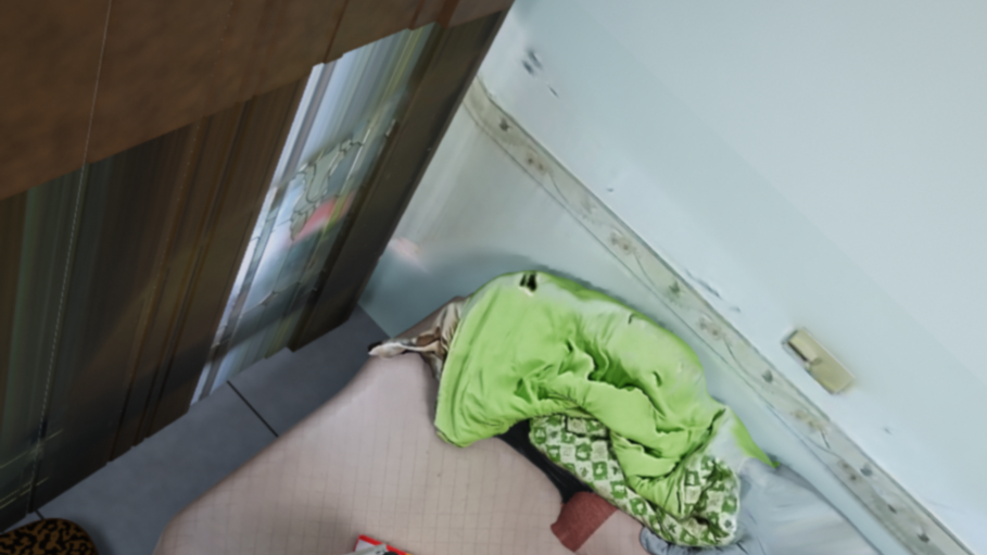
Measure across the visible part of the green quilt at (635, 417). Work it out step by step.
True size ≈ 77.7 cm
Edge pixels: (452, 336), (741, 464)
Size in pixels = sqrt((741 - 452)^2 + (464 - 336)^2) = 316 px
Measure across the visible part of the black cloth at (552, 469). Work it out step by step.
True size ≈ 23.5 cm
Edge pixels: (508, 429), (576, 491)
Size in pixels = sqrt((576 - 508)^2 + (491 - 429)^2) = 92 px
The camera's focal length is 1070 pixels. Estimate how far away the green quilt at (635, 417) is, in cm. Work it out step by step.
Distance from the camera = focal length * true size / size in pixels = 1070 * 77.7 / 316 = 263.1 cm
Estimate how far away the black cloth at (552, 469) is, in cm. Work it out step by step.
Distance from the camera = focal length * true size / size in pixels = 1070 * 23.5 / 92 = 273.3 cm
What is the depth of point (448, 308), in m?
2.76
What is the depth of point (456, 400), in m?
2.68
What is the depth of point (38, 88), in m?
1.41
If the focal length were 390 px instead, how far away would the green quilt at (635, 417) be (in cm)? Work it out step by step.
Distance from the camera = focal length * true size / size in pixels = 390 * 77.7 / 316 = 95.9 cm
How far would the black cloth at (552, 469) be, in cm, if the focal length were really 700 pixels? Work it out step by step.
Distance from the camera = focal length * true size / size in pixels = 700 * 23.5 / 92 = 178.8 cm
